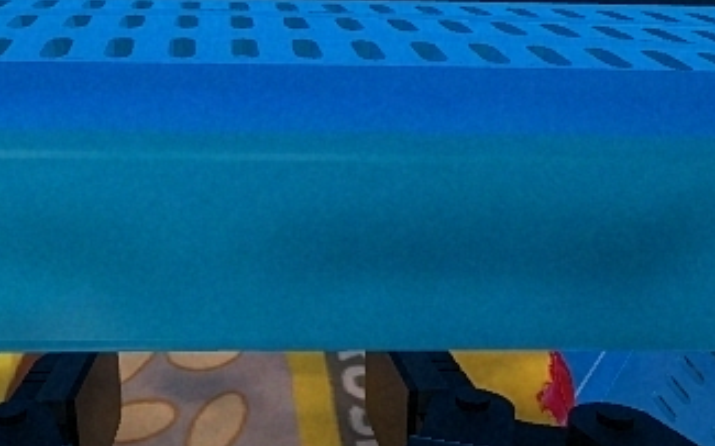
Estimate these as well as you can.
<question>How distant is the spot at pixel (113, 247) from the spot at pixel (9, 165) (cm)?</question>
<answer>Around 0.7 centimeters.</answer>
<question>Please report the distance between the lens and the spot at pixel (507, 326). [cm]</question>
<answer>Around 4.8 centimeters.</answer>
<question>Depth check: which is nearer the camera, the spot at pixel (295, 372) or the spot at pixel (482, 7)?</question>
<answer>The spot at pixel (482, 7).</answer>
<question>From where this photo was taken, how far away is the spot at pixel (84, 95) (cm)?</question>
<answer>Around 3.6 centimeters.</answer>
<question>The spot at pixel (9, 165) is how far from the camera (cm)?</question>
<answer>Around 3.5 centimeters.</answer>
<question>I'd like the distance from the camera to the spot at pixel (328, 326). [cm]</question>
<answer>Around 4.6 centimeters.</answer>
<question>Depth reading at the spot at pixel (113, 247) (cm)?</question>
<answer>Around 3.9 centimeters.</answer>
